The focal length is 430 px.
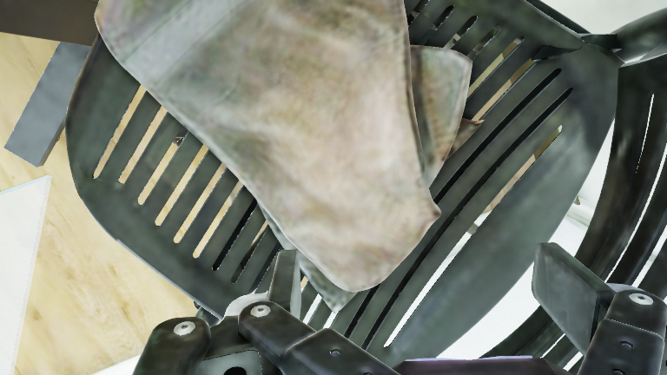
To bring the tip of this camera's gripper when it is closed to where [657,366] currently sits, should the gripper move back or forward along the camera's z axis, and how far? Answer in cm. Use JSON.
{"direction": "back", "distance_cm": 8.8}

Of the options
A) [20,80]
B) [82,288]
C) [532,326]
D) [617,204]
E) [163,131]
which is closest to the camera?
[617,204]

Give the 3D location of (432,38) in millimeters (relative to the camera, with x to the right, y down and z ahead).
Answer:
(98, -148, 425)

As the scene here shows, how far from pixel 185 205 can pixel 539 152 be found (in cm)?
75.5

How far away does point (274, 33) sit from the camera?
16.01 inches

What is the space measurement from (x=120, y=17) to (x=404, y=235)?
0.320 metres

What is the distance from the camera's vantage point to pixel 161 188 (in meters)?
0.448

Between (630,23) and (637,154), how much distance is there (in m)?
0.134

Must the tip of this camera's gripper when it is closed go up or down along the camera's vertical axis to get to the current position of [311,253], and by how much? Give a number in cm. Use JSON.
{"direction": "down", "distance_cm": 4.3}

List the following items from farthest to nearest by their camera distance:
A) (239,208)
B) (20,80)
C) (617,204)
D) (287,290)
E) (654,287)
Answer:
(20,80) > (239,208) > (617,204) > (654,287) > (287,290)

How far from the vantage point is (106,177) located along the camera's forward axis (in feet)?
1.432

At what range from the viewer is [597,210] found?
14.83 inches

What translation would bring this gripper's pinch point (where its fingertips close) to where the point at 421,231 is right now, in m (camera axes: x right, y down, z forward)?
(0.050, 0.013, 0.219)

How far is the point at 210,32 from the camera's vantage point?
40.3 centimetres

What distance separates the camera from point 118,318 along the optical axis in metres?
1.014

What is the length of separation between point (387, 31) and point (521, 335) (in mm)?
303

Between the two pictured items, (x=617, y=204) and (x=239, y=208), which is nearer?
(x=617, y=204)

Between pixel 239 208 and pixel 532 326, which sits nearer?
pixel 532 326

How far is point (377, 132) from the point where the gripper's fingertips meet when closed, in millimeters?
203

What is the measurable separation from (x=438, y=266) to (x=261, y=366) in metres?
0.421

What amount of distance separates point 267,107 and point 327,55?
0.078m

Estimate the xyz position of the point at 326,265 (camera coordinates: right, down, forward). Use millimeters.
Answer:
(-7, 81, 445)

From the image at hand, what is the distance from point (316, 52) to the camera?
0.406 metres

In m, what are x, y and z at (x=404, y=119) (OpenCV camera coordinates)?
(0.058, -0.056, 0.352)

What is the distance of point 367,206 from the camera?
37.4cm

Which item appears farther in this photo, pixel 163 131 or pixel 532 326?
pixel 163 131

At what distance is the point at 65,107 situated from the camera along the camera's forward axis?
0.811 m
